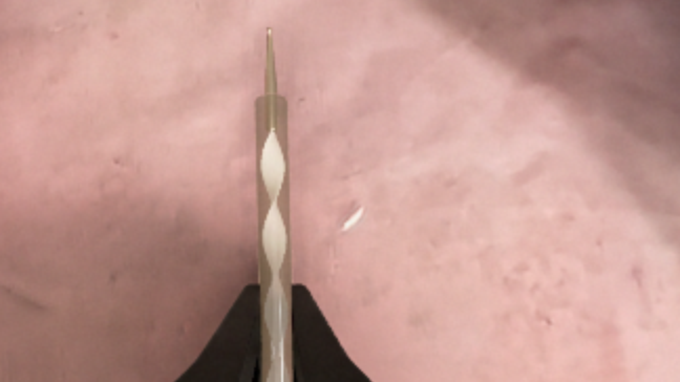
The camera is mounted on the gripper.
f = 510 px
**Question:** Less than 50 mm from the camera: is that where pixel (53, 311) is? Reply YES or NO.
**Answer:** NO.

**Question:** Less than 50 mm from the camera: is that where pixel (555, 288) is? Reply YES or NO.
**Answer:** NO.

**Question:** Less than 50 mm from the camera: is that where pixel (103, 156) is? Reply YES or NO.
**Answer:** NO.

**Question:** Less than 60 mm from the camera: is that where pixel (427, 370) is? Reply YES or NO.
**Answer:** NO.

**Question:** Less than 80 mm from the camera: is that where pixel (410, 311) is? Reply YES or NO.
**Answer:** NO.

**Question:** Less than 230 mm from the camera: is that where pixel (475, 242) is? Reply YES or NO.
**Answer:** YES.

